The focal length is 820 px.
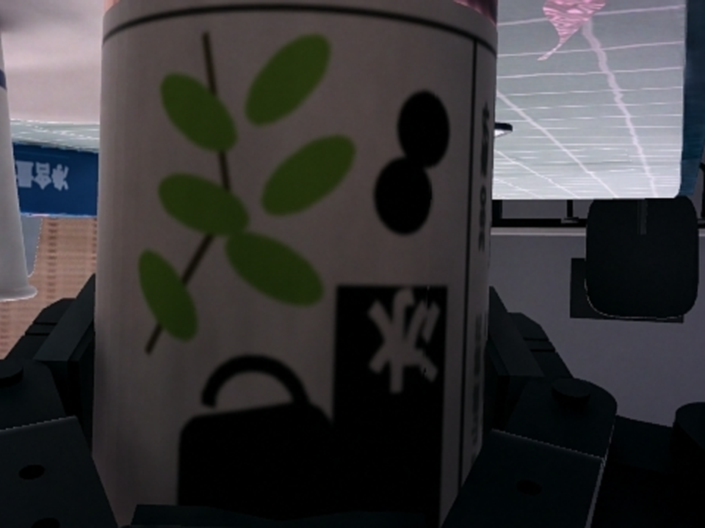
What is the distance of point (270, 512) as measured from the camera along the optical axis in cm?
10.4

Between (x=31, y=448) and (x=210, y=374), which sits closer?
(x=31, y=448)

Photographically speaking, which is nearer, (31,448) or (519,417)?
(31,448)

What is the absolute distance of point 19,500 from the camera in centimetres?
7.6

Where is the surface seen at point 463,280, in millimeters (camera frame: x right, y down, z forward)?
(16, 2, 116)

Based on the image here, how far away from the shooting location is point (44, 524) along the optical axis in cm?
7.4

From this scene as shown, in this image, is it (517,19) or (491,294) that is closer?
(491,294)

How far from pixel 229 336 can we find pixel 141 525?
0.028 metres

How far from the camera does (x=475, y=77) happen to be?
0.384 feet

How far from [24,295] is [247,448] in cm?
16.2

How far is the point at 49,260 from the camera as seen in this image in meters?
1.196

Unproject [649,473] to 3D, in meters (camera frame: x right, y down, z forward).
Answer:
(0.037, 0.026, 0.105)

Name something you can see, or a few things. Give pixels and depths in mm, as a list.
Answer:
- pink patterned strip (563, 9): 232 mm

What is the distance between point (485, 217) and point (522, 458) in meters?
0.044

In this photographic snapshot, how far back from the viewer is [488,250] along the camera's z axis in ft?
0.412

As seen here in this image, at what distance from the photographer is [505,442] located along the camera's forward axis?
91 mm

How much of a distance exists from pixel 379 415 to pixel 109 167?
0.171ft

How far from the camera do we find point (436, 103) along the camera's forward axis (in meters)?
0.111
